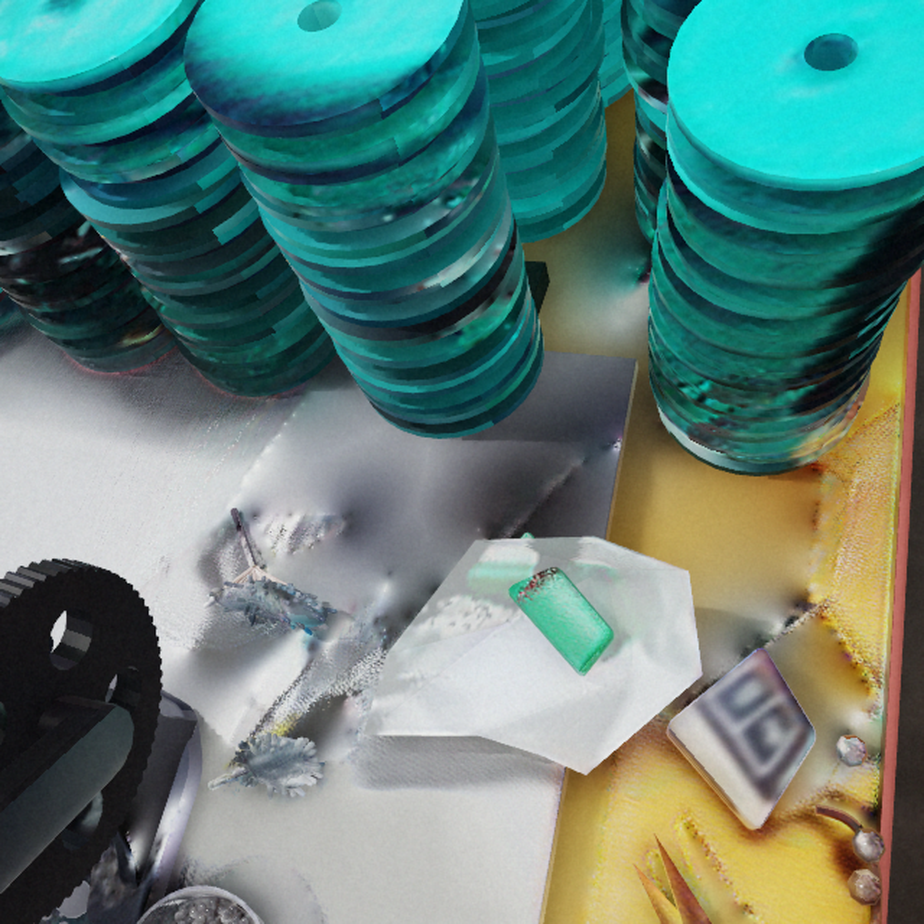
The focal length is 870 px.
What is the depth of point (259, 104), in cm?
21.3
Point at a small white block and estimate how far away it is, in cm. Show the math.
Location: (751, 735)
Edges: (706, 781), (799, 703)
Apparent span = √((799 − 706)² + (781 − 703)²) = 121 px
Actual span ≈ 3.7 cm
Depth = focal length × actual span ÷ apparent span = 870 × 3.7 ÷ 121 = 26.6 cm
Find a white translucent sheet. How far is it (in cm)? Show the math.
Location: (472, 663)
Edges: (411, 623), (700, 675)
Apparent span = √((700 − 411)² + (675 − 623)²) = 294 px
Actual span ≈ 9.3 cm
Depth = focal length × actual span ÷ apparent span = 870 × 9.3 ÷ 294 = 27.5 cm
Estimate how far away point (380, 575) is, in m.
0.317
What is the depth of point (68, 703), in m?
0.208
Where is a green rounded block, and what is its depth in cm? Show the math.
Location: (569, 624)
Edges: (529, 576), (599, 656)
Apparent span = √((599 − 529)² + (656 − 576)²) = 106 px
Actual span ≈ 3.4 cm
Depth = focal length × actual span ÷ apparent span = 870 × 3.4 ÷ 106 = 27.9 cm
